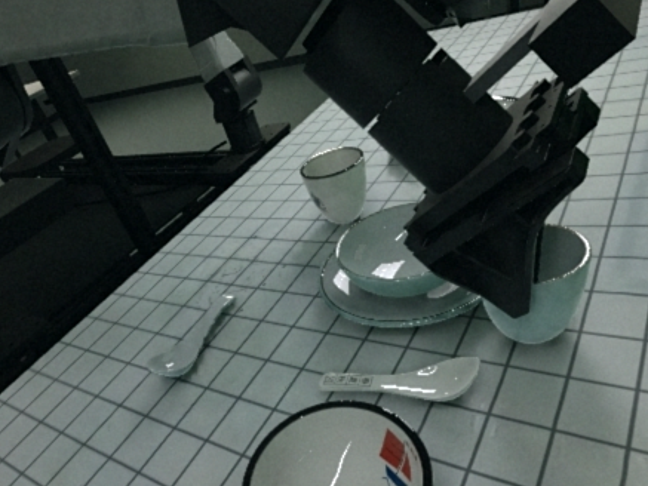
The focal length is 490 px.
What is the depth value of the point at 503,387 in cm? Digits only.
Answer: 36.2
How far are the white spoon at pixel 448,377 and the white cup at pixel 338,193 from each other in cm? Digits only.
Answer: 27.0
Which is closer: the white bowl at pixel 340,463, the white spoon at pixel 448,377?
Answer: white bowl
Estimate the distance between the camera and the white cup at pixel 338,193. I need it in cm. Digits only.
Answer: 57.9
